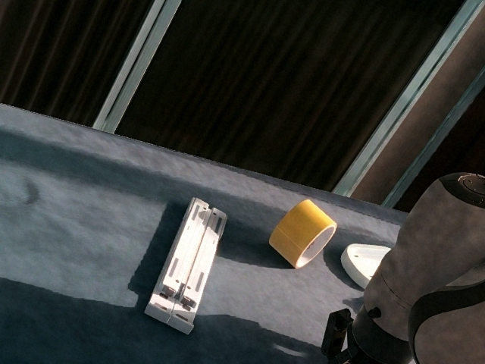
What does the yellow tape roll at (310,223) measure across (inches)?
About 3.4 inches
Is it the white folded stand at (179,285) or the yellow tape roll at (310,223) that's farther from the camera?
The yellow tape roll
